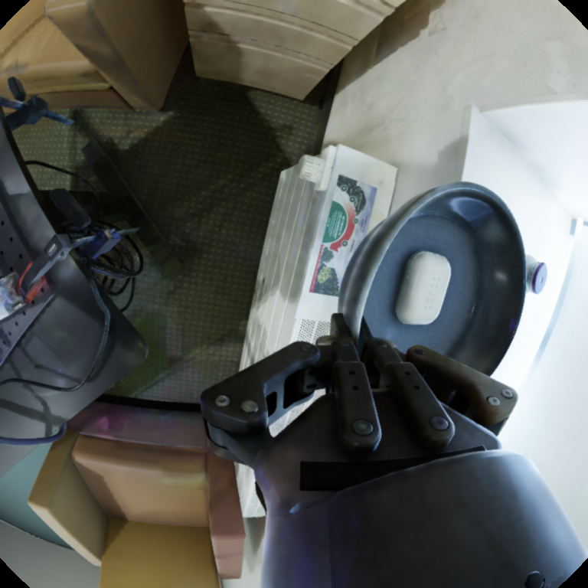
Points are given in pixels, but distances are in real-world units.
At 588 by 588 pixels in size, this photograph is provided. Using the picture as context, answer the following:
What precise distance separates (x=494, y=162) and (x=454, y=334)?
26.7cm

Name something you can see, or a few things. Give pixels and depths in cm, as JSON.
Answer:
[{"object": "cord", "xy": [101, 305], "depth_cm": 24.9}, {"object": "white rounded box", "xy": [423, 302], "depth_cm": 19.6}]

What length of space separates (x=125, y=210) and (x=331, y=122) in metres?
0.708

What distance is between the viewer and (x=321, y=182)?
409mm

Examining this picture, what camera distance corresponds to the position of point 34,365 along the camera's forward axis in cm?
24.9

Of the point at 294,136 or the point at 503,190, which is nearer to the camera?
the point at 503,190

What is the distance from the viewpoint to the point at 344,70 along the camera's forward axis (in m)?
0.715

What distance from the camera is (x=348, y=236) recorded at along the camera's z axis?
1.454ft

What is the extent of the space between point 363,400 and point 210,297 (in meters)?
1.015

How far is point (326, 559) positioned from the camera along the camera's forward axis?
2.8 cm

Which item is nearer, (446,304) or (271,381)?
(271,381)

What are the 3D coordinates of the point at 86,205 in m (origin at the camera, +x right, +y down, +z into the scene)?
(-0.449, -0.191, 0.447)

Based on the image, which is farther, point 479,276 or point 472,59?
point 472,59

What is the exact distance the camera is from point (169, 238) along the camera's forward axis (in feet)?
3.021

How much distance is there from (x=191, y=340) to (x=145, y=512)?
0.867m

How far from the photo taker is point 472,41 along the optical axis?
0.752 ft

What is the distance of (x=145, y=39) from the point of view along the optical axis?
1.184ft

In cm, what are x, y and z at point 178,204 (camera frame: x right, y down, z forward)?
(-41.7, -32.3, 89.0)
